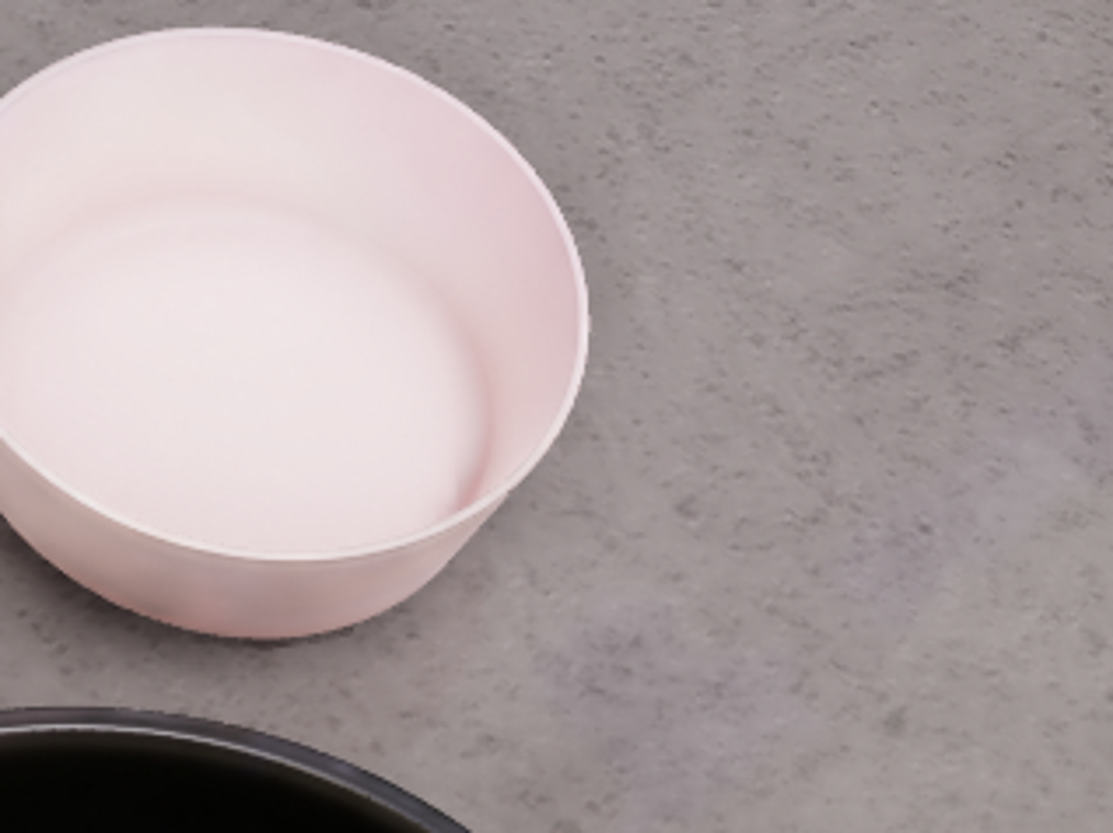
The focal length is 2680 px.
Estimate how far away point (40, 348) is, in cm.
50.2
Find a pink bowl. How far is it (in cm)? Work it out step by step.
Position in the image: (250, 414)
Opposite edges: (21, 533), (456, 98)
Size in pixels = sqrt((456 - 21)**2 + (533 - 98)**2) = 615 px
Real size ~ 11.7 cm
Distance = focal length * real size / size in pixels = 2680 * 11.7 / 615 = 51.0 cm
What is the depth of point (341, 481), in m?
0.501
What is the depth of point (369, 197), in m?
0.525
